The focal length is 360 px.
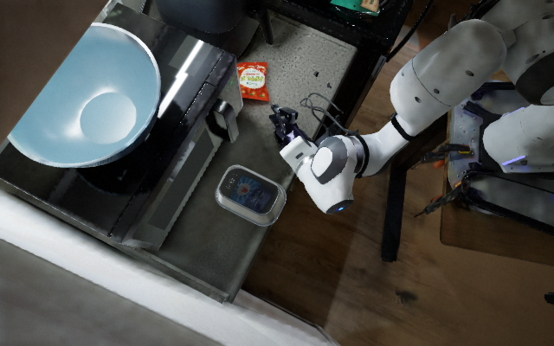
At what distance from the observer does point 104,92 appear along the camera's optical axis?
791 millimetres

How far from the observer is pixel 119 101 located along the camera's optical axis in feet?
2.583

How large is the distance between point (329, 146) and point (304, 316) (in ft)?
4.087

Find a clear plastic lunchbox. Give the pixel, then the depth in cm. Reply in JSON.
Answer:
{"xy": [244, 183], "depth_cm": 95.4}

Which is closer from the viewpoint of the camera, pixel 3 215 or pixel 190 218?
pixel 3 215

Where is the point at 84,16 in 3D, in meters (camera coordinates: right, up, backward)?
(-0.251, 0.205, -0.472)

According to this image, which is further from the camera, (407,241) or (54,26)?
(407,241)

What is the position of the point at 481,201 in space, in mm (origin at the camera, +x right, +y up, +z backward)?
(593, -84, -1048)

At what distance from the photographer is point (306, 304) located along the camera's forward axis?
5.819 ft

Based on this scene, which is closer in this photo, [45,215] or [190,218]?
[45,215]

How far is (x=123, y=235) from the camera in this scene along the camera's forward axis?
717mm

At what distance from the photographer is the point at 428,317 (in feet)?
5.817

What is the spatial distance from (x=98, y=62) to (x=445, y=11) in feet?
7.187

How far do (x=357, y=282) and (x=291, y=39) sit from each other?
4.016 feet

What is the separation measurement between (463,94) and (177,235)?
76.6 centimetres

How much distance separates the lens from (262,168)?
1049mm

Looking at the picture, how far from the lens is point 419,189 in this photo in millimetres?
1942

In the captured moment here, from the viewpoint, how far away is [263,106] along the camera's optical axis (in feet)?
3.609
